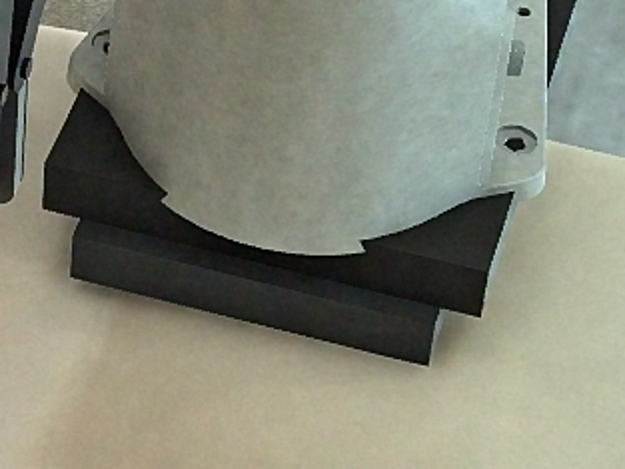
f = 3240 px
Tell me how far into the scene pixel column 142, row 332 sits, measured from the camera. Roughly 4.0 feet
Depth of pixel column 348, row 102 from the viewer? Roughly 3.8 feet
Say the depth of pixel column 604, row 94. Roughly 6.4 feet
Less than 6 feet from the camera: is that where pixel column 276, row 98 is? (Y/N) Y
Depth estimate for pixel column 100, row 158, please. Roughly 4.0 feet
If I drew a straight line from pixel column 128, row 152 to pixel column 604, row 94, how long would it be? Roughly 2.6 feet
